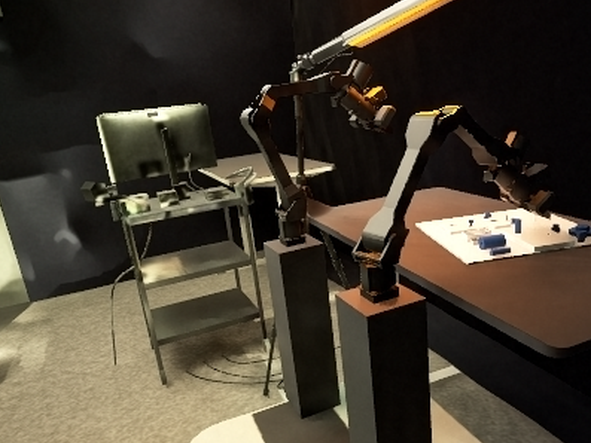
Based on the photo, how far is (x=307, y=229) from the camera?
5.800 feet

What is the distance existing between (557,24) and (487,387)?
1.439 metres

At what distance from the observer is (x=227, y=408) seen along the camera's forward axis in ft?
7.090

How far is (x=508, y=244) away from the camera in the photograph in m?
1.226

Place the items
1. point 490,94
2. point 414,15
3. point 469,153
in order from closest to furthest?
1. point 414,15
2. point 490,94
3. point 469,153

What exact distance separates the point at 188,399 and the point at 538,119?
1.911 m

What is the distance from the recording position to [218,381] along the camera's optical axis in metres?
2.374

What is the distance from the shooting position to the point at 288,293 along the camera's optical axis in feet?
4.729

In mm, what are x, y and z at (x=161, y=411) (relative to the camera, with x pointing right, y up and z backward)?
(-594, -848, -2205)

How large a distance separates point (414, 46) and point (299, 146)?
1210 millimetres

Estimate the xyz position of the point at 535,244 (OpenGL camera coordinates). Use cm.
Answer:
(57.5, -5.6, -116.3)

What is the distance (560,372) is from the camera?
6.607 ft

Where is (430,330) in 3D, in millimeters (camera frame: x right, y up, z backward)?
(723, -583, -2582)

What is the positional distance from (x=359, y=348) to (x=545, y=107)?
137.1 centimetres

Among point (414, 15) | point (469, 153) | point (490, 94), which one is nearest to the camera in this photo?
point (414, 15)

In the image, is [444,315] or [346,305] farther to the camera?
[444,315]

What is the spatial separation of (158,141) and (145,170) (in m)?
0.151

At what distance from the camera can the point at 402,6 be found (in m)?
1.431

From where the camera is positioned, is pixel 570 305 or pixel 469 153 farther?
pixel 469 153

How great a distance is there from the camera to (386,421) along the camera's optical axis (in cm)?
102.2

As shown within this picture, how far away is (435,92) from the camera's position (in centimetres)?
249.9

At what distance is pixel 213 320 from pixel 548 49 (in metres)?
1.883

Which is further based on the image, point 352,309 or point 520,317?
point 352,309
